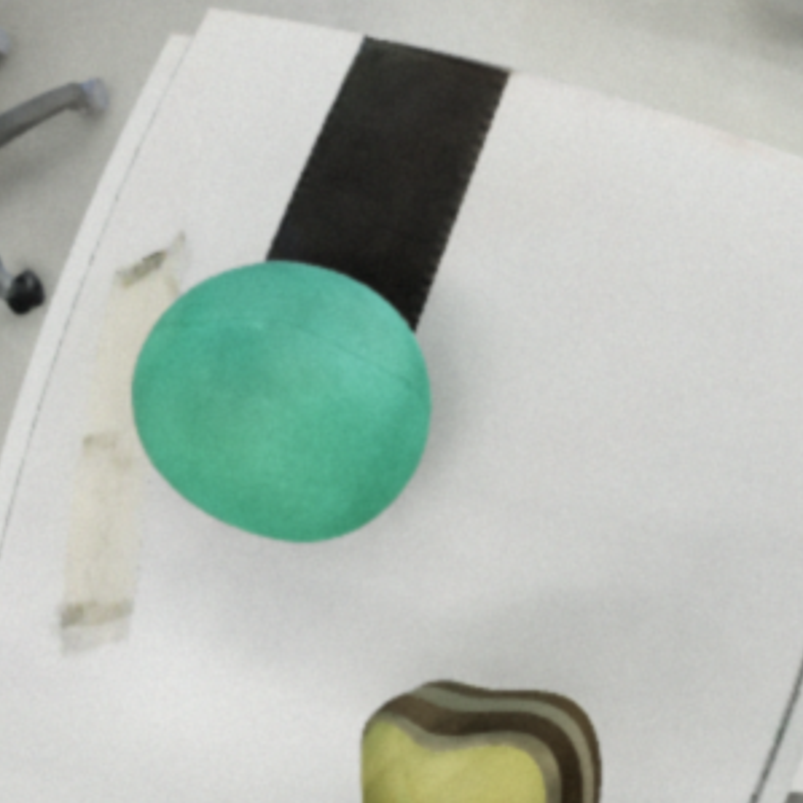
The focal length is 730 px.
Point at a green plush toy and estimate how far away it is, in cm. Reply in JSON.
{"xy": [323, 406], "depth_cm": 13.9}
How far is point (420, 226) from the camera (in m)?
0.205
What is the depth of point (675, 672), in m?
0.176
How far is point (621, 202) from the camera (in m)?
0.205
